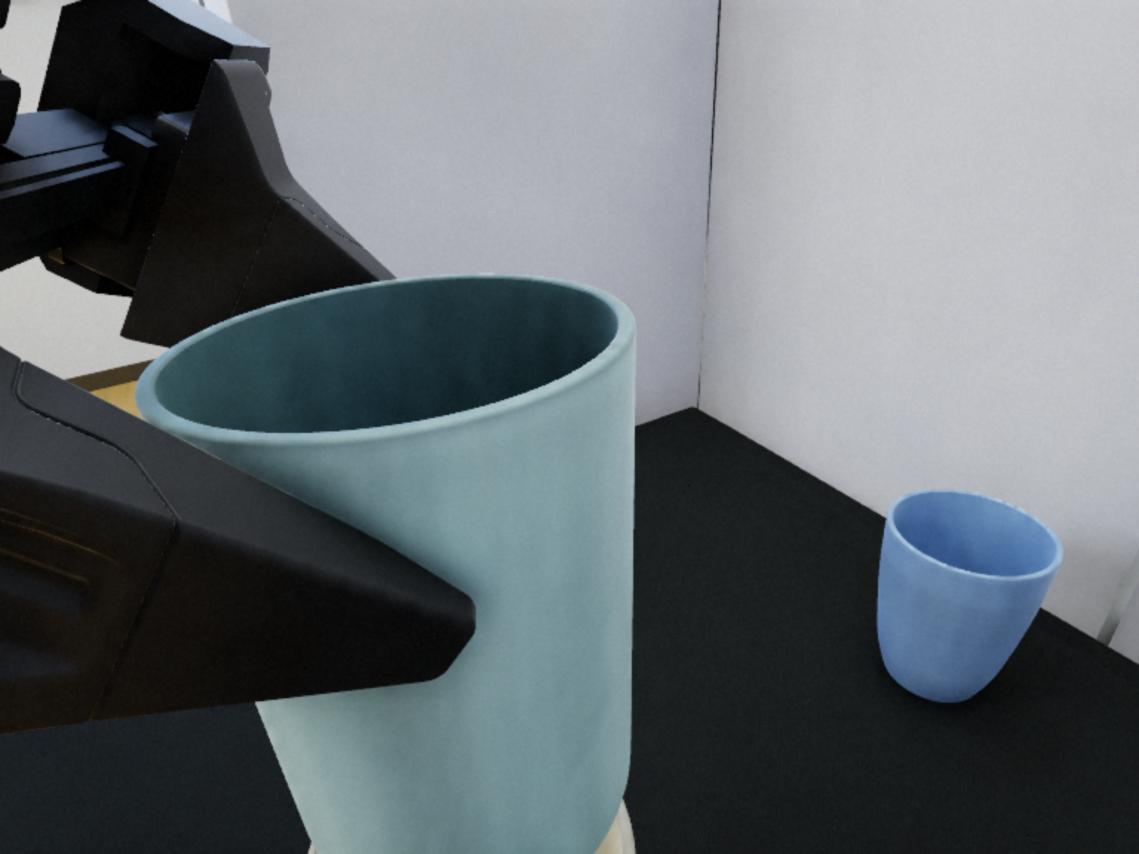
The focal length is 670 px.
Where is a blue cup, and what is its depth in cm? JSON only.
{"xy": [936, 578], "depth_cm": 34.1}
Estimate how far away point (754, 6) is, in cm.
53.5
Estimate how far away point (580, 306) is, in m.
0.115
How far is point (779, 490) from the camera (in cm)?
58.0
